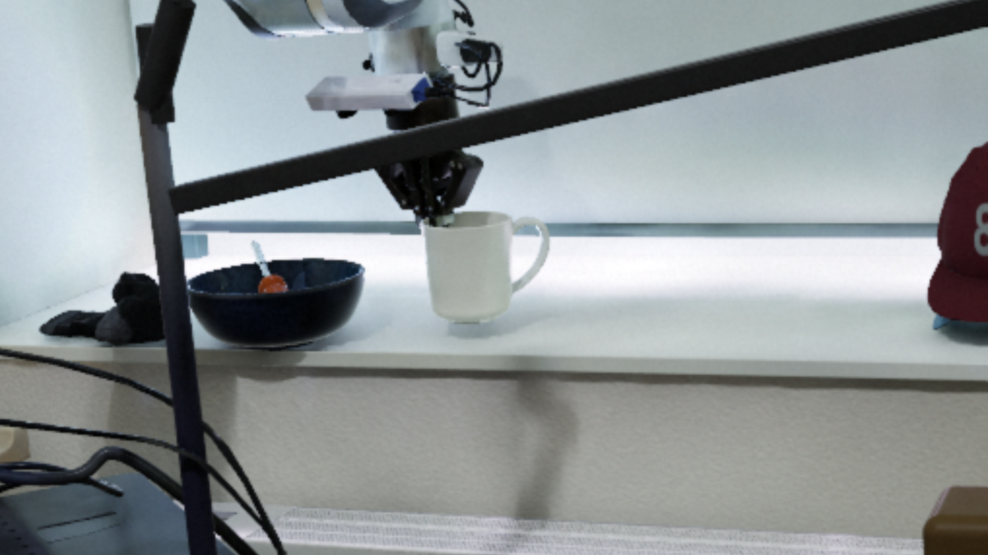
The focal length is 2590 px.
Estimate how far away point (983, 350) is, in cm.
234.4
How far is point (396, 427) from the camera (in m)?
2.581
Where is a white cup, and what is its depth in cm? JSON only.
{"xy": [478, 270], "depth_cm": 254.0}
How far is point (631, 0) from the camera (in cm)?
277.7
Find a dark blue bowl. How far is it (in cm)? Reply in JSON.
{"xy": [288, 315], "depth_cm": 254.5}
